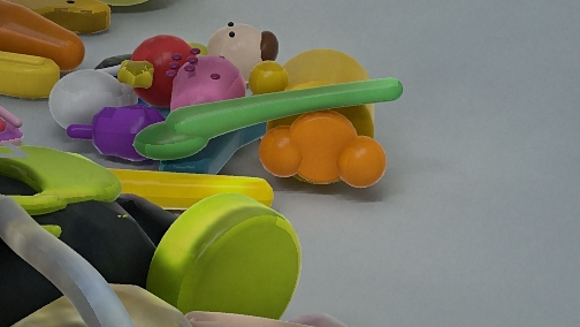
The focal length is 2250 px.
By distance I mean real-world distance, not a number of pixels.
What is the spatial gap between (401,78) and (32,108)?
176 millimetres

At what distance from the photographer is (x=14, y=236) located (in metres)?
0.599

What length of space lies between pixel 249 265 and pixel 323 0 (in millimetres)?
456

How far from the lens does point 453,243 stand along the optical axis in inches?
32.74

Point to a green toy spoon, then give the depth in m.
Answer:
[174, 135], 0.849 m

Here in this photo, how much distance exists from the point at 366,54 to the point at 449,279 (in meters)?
0.258

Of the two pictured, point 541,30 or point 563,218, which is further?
point 541,30

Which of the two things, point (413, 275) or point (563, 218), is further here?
point (563, 218)

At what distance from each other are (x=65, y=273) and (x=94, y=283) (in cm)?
1.5

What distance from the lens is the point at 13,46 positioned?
95.6cm

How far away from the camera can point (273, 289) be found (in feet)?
2.260

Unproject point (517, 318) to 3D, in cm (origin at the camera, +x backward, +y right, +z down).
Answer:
(-77.3, 7.8, 5.3)

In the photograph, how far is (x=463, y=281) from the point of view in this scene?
799mm

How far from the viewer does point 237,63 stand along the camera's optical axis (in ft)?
3.175

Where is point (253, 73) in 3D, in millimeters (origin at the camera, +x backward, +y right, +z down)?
(-868, -14, -35)

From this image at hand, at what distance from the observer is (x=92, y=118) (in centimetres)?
88.8

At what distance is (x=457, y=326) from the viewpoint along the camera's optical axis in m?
0.762

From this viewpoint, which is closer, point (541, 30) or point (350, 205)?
point (350, 205)
